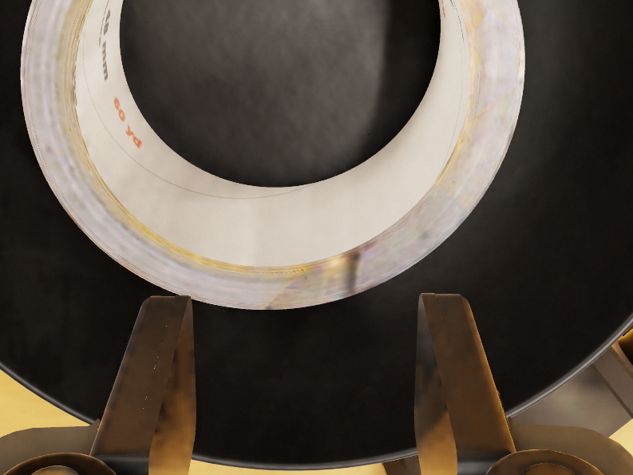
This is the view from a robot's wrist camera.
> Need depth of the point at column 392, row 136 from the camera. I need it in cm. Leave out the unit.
24.8
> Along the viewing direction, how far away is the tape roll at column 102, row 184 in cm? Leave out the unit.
19.7
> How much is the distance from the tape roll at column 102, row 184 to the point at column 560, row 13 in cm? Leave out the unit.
11.0
